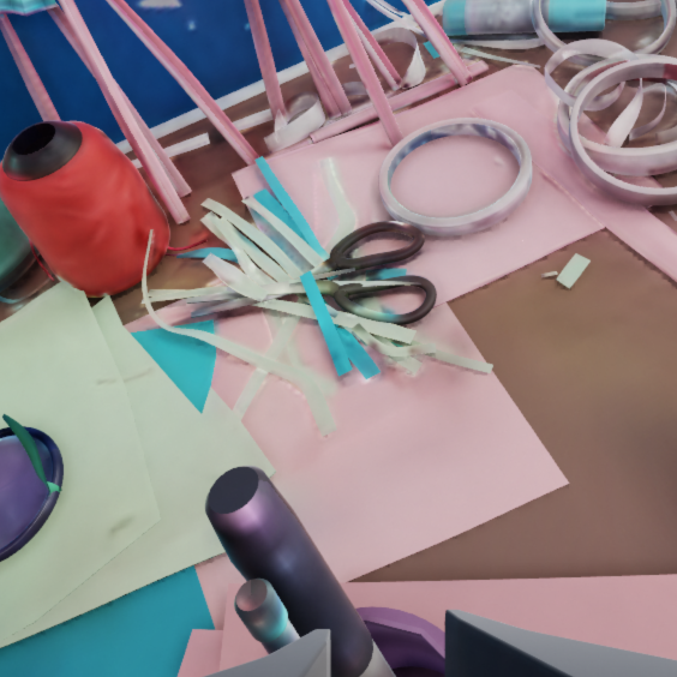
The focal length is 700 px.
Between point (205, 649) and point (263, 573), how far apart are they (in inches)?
6.15

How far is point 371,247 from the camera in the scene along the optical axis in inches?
15.25

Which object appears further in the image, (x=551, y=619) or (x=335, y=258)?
(x=335, y=258)

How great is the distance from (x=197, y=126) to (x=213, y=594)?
0.322 m

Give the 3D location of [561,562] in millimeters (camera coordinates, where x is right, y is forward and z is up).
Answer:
(87, 281, -85)

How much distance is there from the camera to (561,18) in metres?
0.435

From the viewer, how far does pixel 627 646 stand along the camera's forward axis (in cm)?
25.7

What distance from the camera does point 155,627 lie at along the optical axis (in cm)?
30.5

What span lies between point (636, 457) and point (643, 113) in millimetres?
216

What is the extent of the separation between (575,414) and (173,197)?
0.875ft

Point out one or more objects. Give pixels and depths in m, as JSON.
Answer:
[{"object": "red thread spool", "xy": [69, 222], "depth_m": 0.366}]

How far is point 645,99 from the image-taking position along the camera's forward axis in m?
0.401

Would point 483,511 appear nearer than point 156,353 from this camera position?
Yes

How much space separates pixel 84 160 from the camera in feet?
1.174

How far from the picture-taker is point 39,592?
323 millimetres

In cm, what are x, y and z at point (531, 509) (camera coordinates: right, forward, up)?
(7.9, 29.4, -6.9)

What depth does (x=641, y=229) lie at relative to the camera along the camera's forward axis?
350 millimetres

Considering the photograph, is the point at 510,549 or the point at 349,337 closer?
the point at 510,549
